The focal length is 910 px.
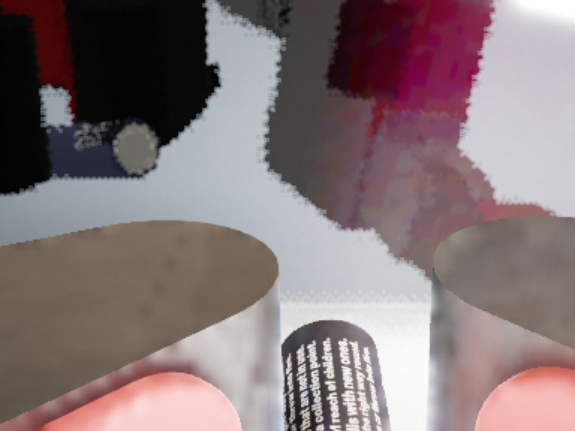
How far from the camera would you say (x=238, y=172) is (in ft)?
0.547

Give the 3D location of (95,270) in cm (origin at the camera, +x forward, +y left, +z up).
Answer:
(8.5, 1.8, -0.5)

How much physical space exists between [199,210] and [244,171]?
0.036 ft

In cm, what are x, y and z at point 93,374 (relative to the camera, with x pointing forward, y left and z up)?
(6.8, 1.4, -1.2)

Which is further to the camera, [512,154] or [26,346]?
[512,154]

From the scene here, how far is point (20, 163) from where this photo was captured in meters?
0.151

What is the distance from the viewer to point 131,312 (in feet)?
0.254

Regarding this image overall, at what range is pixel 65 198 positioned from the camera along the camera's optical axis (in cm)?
15.6

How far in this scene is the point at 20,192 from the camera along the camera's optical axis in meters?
0.152

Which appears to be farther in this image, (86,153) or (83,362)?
(86,153)

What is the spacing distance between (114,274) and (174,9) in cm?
7.8

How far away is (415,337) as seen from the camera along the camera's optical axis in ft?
0.648

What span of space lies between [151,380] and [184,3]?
0.095 metres

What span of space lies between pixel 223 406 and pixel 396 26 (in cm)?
11.0

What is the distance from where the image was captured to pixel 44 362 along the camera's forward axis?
0.230ft

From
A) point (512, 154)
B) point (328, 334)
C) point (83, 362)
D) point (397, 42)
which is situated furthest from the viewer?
point (512, 154)

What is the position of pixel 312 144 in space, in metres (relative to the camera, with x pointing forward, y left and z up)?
(0.171, -0.005, 0.013)

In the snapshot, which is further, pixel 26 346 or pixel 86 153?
pixel 86 153

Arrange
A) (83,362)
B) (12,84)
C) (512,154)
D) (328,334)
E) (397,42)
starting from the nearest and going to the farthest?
(83,362)
(328,334)
(12,84)
(397,42)
(512,154)

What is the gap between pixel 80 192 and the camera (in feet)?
0.512

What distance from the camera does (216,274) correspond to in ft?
0.275

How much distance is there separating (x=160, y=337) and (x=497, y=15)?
4.97 inches

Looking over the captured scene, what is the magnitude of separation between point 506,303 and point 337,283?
108 millimetres
